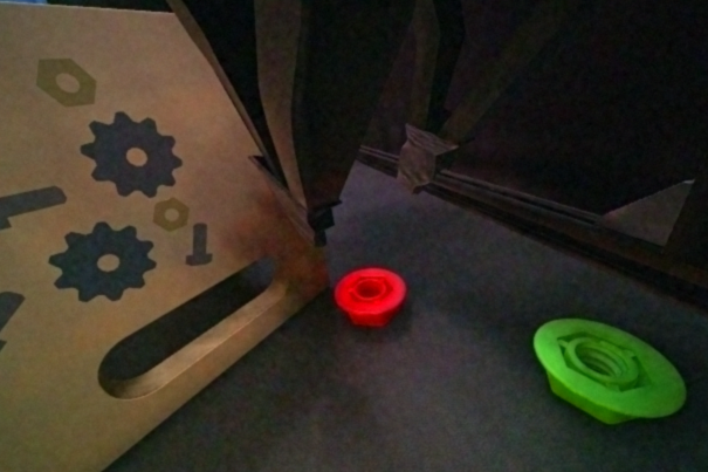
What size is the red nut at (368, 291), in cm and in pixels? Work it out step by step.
True span: about 3.0 cm
Opposite edges: (351, 274), (393, 316)
Span in the image = sqrt((393 - 351)^2 + (316 - 274)^2) = 59 px
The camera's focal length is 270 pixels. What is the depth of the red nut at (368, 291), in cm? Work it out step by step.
Depth = focal length * true span / span in the image = 270 * 3.0 / 59 = 13.7 cm
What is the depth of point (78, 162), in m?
0.073
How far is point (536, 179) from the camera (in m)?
0.189
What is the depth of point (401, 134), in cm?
33.6
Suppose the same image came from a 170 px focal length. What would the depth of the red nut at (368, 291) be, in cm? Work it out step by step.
Depth = focal length * true span / span in the image = 170 * 3.0 / 59 = 8.6 cm
